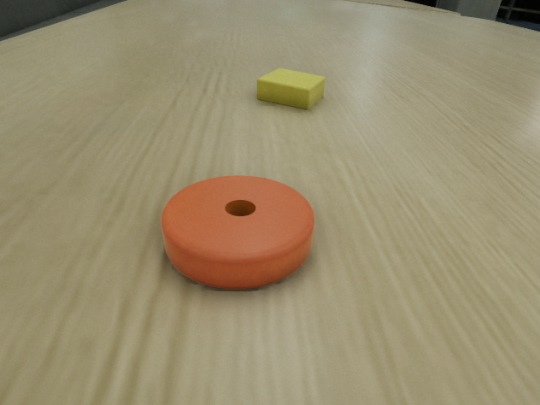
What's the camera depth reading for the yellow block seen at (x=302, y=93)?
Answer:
0.182 m
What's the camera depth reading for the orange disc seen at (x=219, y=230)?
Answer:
0.080 m
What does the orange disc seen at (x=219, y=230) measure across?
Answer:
0.034 m
